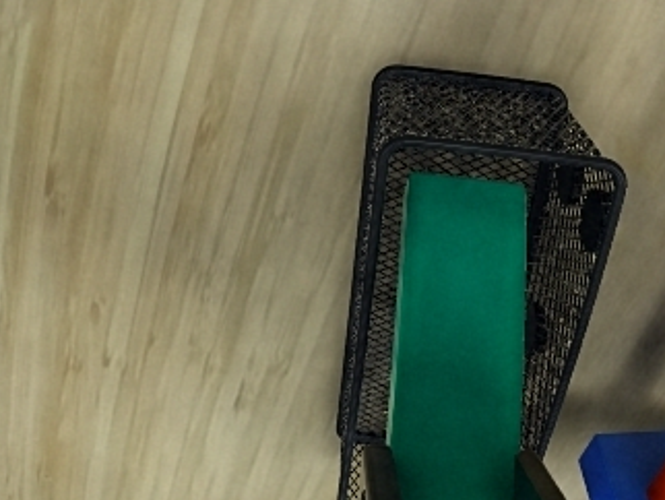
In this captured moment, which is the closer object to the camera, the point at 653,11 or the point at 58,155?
the point at 653,11

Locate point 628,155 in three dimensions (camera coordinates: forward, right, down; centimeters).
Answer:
(22.7, 9.5, -3.1)

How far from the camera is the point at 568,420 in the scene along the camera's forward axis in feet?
0.922

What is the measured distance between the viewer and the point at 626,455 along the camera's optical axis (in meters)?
0.238

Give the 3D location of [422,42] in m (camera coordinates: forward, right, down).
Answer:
(0.213, 0.026, -0.061)

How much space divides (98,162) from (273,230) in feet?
0.203

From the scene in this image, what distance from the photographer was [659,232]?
0.239 metres

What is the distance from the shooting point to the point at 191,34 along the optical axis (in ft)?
0.702

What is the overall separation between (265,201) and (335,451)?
0.112 metres

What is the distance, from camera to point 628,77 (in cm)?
21.4

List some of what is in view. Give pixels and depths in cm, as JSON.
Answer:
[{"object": "green block", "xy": [463, 418], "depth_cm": 16.1}, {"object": "black mesh container", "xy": [550, 158], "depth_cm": 16.4}]

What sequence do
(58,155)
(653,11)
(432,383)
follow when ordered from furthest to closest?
(58,155) → (653,11) → (432,383)

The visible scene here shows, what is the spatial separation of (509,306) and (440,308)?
0.016 m

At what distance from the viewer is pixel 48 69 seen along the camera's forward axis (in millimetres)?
220

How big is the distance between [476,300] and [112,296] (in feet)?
0.470

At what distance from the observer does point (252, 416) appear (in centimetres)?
28.5

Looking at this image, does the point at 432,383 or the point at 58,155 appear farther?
the point at 58,155

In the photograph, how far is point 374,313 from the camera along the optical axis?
26.0cm
